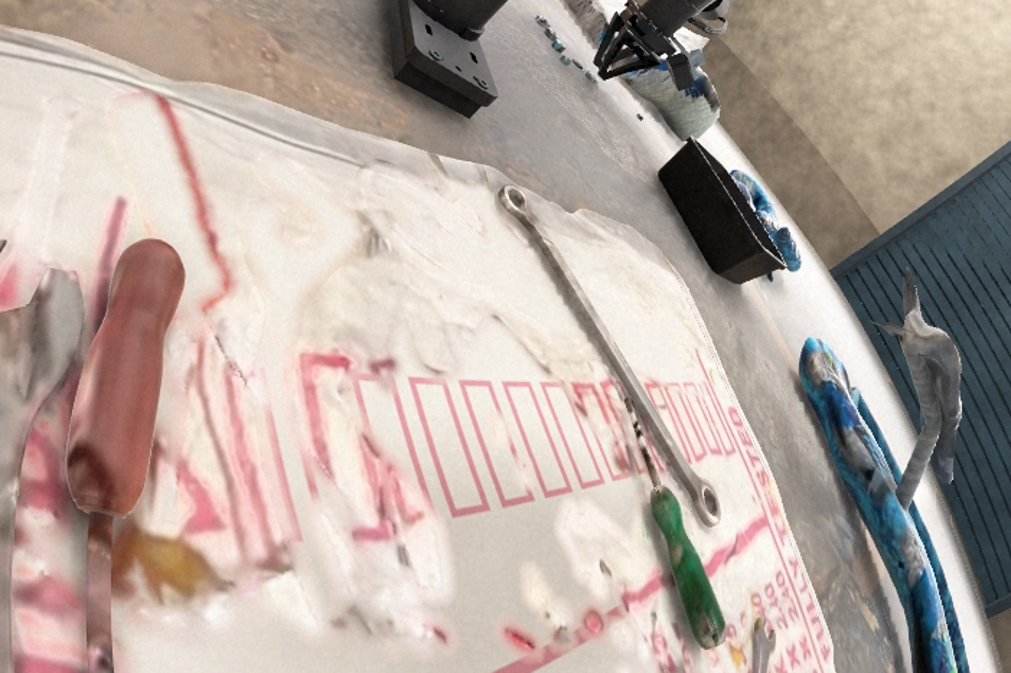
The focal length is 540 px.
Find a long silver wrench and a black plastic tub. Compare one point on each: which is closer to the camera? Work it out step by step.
Long silver wrench: pixel (662, 437), depth: about 28.5 cm
Black plastic tub: pixel (742, 239), depth: about 53.0 cm
Compare the depths: 28.5 < 53.0
Answer: long silver wrench
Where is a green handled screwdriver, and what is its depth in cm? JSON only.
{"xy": [682, 554], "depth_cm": 23.0}
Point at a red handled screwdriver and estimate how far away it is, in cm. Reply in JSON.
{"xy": [111, 474], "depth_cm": 7.7}
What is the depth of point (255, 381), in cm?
13.6
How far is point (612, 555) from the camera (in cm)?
21.4
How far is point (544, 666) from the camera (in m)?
0.157
